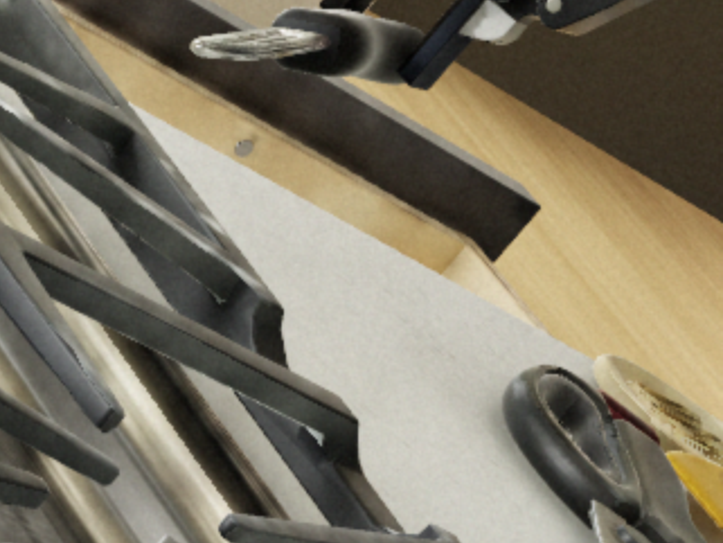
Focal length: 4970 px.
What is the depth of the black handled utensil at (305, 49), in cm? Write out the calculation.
Actual size ≈ 1.9 cm
Opposite edges: (303, 71), (311, 9)
Size in the image = sqrt((311 - 303)^2 + (71 - 9)^2) = 63 px
Depth = focal length * actual size / size in the image = 4970 * 1.9 / 63 = 149.9 cm
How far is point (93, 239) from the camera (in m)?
1.415
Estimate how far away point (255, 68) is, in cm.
206.5
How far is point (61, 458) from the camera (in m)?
1.074
